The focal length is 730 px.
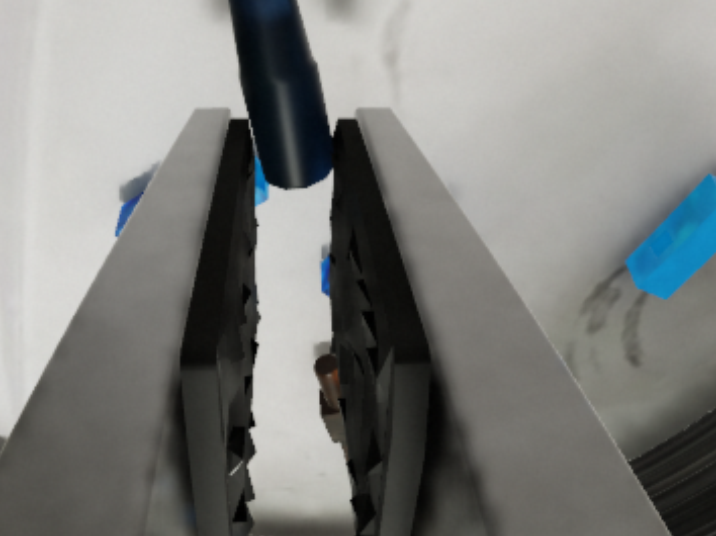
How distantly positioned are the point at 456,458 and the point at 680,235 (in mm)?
116

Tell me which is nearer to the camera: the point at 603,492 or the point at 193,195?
the point at 603,492

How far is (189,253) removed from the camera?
0.046 metres

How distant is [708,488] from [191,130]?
0.585 ft

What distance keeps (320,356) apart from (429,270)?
0.114m

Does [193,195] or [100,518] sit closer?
[100,518]

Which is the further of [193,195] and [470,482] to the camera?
[193,195]

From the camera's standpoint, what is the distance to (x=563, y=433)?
0.032m

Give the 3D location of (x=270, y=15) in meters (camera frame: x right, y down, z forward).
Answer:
(-0.008, -0.023, 0.063)

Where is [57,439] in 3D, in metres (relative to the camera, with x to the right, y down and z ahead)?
(-0.013, 0.008, 0.030)

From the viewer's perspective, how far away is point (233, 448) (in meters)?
0.043

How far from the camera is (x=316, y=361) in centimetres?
15.6

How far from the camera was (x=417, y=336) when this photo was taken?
4.0cm

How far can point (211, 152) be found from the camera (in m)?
0.062

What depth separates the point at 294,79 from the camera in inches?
2.65

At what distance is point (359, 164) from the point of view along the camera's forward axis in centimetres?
6.3

